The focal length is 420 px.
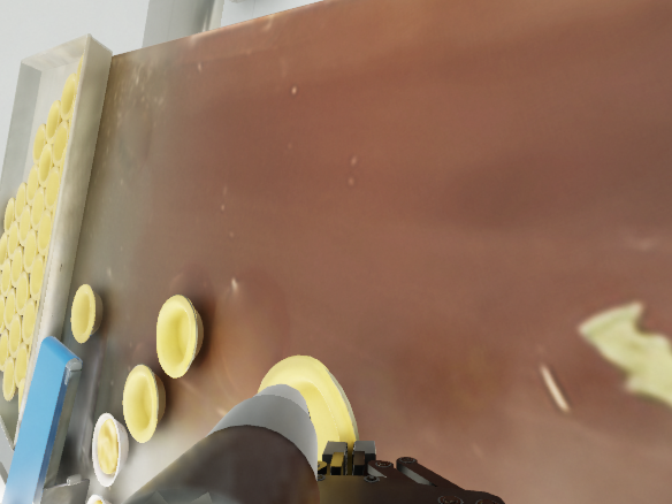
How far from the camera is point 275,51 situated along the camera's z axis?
1.199 ft

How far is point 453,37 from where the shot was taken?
0.799 ft

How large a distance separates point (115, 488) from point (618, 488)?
0.52 metres

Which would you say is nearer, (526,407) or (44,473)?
(526,407)

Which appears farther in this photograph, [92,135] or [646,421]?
[92,135]

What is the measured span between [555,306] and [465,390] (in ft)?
0.22

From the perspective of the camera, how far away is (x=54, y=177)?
2.384 ft

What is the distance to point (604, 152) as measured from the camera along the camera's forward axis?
183 mm

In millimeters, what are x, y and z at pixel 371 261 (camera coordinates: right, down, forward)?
(24, 6, 273)

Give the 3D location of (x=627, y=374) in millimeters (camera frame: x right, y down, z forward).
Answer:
(125, 52, 171)

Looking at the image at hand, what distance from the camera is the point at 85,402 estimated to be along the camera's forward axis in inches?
22.99

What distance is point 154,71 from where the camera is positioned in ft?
1.75

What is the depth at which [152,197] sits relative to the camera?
505mm

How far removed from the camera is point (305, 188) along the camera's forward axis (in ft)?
1.06

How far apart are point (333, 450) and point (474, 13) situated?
9.49 inches

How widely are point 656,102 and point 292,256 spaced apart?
0.794 ft

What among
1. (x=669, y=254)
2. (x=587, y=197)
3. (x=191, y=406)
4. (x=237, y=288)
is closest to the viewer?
(x=669, y=254)
